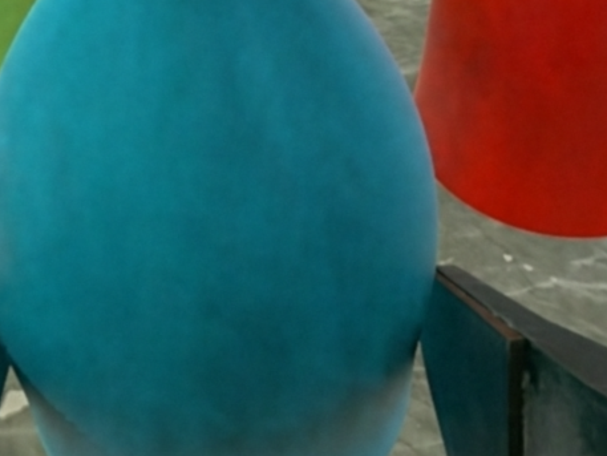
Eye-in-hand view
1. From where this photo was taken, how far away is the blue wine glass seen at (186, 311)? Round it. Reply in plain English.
The depth of the blue wine glass seen at (186, 311) is 10 centimeters.
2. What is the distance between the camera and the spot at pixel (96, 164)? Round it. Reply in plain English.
The distance from the camera to the spot at pixel (96, 164) comes out to 9 centimeters.
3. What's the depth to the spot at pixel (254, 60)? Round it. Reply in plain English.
In camera coordinates, the spot at pixel (254, 60) has a depth of 9 centimeters.
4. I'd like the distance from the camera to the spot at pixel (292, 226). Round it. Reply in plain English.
In this image, the depth of the spot at pixel (292, 226) is roughly 9 centimeters.
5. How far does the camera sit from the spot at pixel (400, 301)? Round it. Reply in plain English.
The distance from the camera to the spot at pixel (400, 301) is 11 centimeters.
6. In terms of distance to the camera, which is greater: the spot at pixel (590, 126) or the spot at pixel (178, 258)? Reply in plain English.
Comparing how far the spot at pixel (590, 126) and the spot at pixel (178, 258) are from the camera, the farther is the spot at pixel (590, 126).
